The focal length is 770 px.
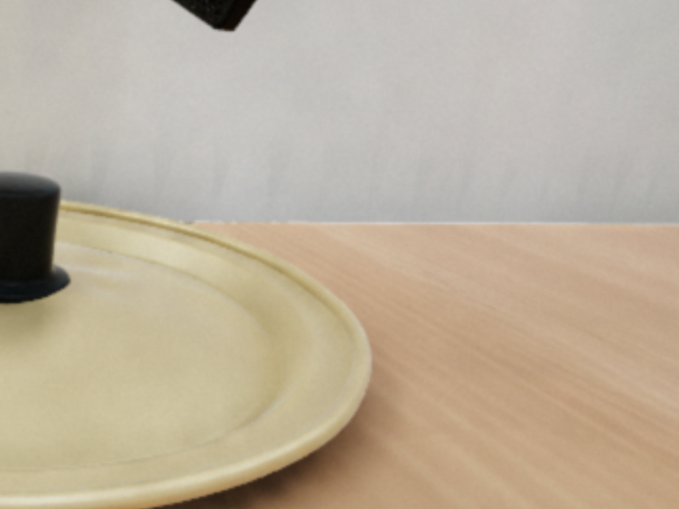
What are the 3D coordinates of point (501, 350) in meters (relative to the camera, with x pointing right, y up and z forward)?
(0.041, -0.025, 0.221)

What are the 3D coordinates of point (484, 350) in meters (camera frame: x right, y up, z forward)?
(0.036, -0.025, 0.218)

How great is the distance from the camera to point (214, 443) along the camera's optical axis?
128mm

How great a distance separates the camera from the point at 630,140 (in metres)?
0.420

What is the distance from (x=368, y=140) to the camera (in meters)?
0.333

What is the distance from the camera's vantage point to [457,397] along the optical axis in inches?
7.30

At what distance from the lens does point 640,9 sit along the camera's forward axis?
39.5 cm

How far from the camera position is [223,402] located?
0.153 metres

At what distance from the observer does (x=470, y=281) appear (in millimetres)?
281

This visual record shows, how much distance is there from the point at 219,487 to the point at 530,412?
0.299 ft

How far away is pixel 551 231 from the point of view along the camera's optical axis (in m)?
0.387

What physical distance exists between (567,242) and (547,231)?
0.056 feet

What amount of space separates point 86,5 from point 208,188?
3.31 inches

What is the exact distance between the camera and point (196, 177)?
0.294 meters

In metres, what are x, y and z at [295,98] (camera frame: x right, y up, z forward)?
(-0.018, 0.062, 0.307)
